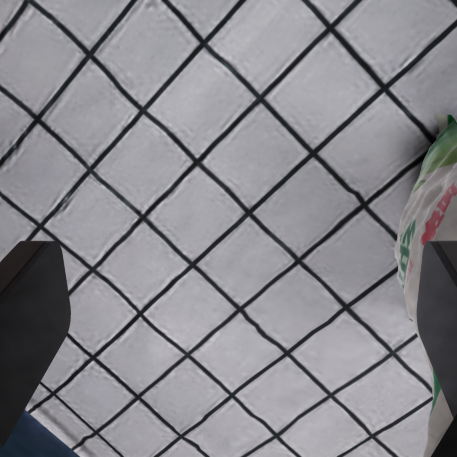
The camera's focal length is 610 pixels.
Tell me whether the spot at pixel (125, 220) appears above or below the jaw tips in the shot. above
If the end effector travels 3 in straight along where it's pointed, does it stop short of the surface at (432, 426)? no
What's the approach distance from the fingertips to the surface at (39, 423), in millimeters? 209 mm
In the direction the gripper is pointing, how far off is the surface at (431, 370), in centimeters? 5.5 cm
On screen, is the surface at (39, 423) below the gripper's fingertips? yes
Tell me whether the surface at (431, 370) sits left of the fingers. no
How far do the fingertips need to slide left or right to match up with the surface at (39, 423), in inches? 6.0 in to the left
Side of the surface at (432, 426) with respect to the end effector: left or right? right
